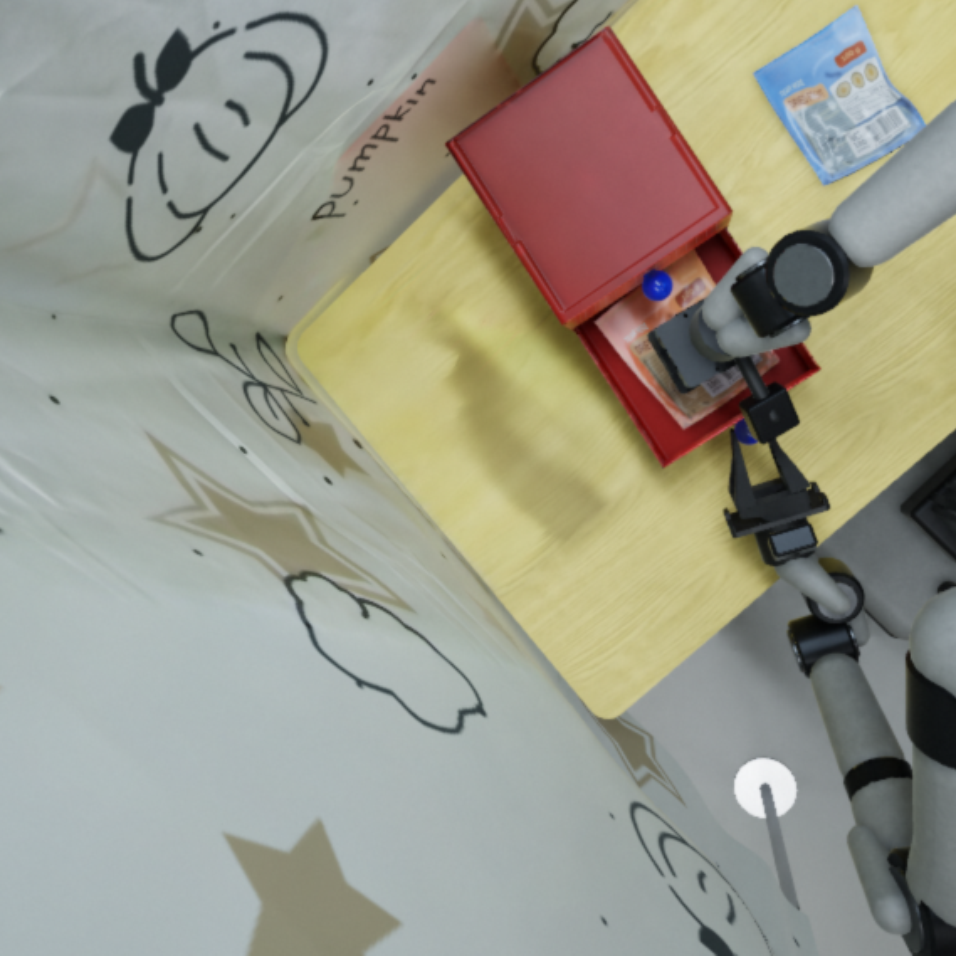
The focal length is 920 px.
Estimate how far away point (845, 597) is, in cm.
93.7
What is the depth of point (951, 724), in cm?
61.7
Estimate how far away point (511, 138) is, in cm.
88.3
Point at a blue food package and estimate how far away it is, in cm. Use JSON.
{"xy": [837, 89], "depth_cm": 103.0}
